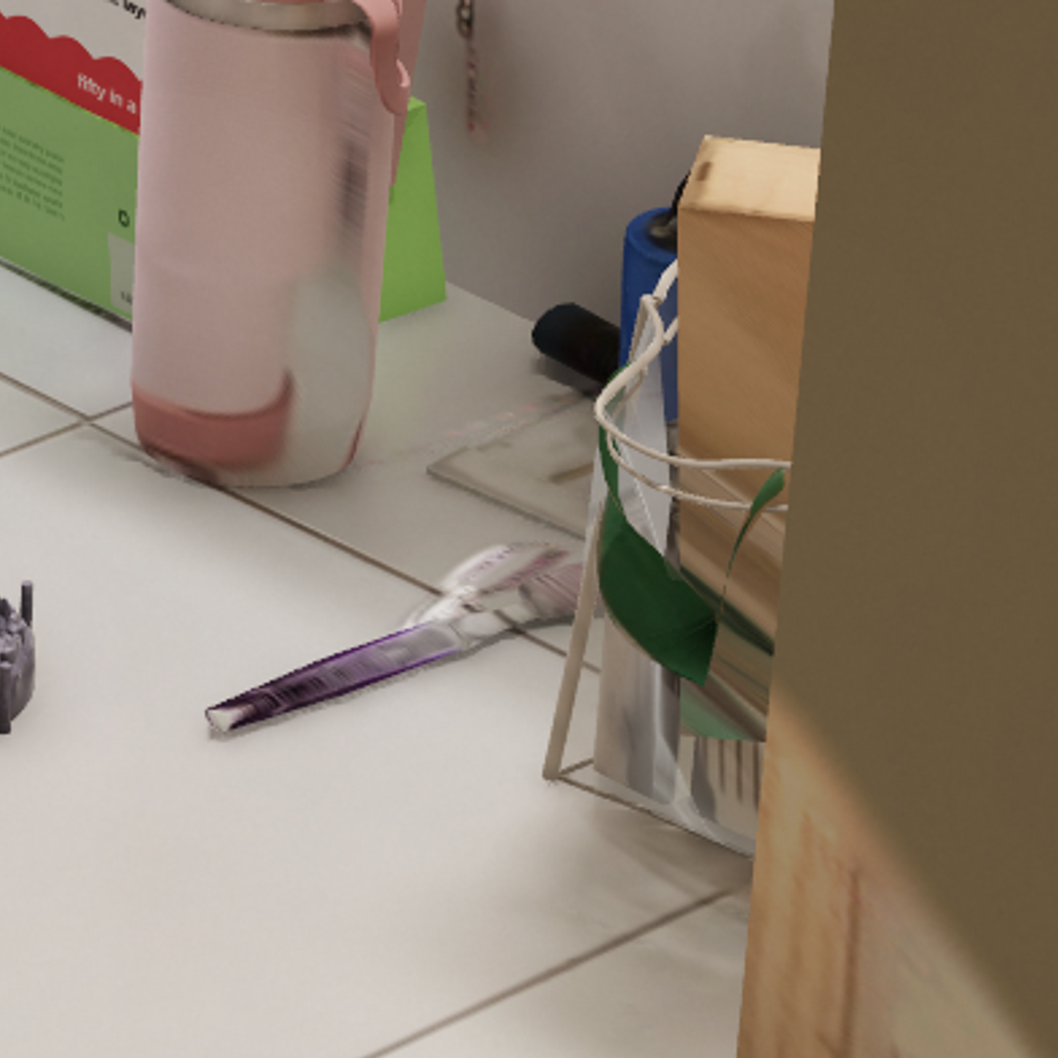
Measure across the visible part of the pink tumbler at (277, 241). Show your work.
True span ≈ 9.1 cm
Opposite edges: (135, 236), (385, 246)
Span in the image = √((385 − 135)² + (246 − 236)²) = 250 px
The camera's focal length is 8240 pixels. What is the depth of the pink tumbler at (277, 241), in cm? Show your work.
Depth = focal length × true span ÷ span in the image = 8240 × 9.1 ÷ 250 = 299.9 cm
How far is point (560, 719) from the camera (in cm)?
281.9
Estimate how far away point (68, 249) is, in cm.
316.8
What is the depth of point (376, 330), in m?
3.035
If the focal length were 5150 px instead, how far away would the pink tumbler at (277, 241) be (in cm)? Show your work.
Depth = focal length × true span ÷ span in the image = 5150 × 9.1 ÷ 250 = 187.5 cm
